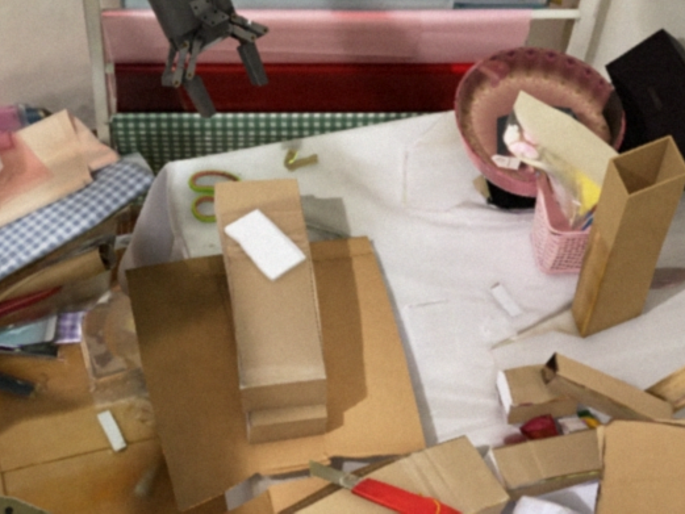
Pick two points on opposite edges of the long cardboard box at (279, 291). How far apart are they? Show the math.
Actual size ≈ 10.5 cm
Edge pixels: (231, 298), (316, 287)
Size in the image = √((316 - 231)² + (298 - 287)²) = 86 px
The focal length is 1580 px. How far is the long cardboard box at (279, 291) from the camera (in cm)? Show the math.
Depth = focal length × actual size / size in the image = 1580 × 10.5 / 86 = 192.9 cm
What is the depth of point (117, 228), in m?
2.949
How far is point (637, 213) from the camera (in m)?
1.864
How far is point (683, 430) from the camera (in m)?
1.820
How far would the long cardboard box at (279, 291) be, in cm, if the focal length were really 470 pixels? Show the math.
Depth = focal length × actual size / size in the image = 470 × 10.5 / 86 = 57.4 cm
